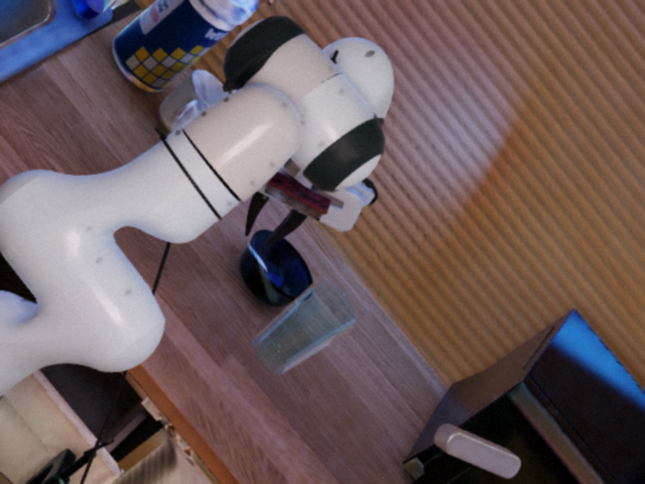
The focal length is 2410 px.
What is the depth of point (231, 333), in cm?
331.8
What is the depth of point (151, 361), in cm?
313.4
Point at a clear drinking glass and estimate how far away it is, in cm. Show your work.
Location: (300, 335)
Edges: (255, 355), (346, 297)
Size in pixels = √((346 − 255)² + (355 − 297)²) = 108 px
Real size ≈ 15.0 cm
Depth = focal length × real size / size in pixels = 2410 × 15.0 / 108 = 334.7 cm
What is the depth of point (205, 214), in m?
2.663
